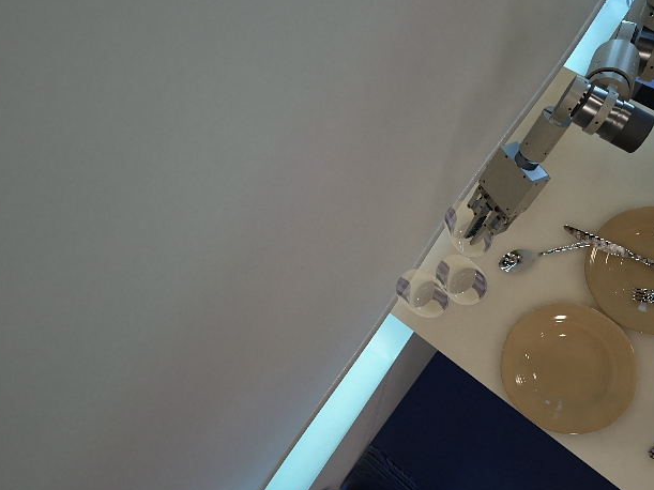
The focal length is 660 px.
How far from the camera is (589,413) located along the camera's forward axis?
113.6cm

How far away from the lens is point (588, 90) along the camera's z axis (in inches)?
34.53

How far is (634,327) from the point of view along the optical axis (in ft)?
3.718

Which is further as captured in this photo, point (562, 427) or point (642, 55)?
point (562, 427)

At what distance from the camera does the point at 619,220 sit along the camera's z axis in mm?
1180

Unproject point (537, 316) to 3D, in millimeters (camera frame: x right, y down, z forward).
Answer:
(383, 129, 1196)

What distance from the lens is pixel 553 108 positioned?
94.1 centimetres

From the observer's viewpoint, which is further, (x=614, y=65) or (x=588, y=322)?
(x=588, y=322)

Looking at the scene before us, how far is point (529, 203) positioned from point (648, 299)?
311mm

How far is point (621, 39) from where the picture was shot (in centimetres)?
103.7

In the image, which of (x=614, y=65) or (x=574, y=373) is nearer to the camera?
(x=614, y=65)

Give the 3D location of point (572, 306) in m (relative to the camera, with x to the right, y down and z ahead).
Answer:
(0.438, 0.110, 1.177)

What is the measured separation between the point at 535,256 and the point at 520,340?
15.9cm

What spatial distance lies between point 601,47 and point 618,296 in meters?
0.430

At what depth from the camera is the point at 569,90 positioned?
0.877 metres

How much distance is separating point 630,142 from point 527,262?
1.311 feet

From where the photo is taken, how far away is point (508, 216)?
1038 millimetres
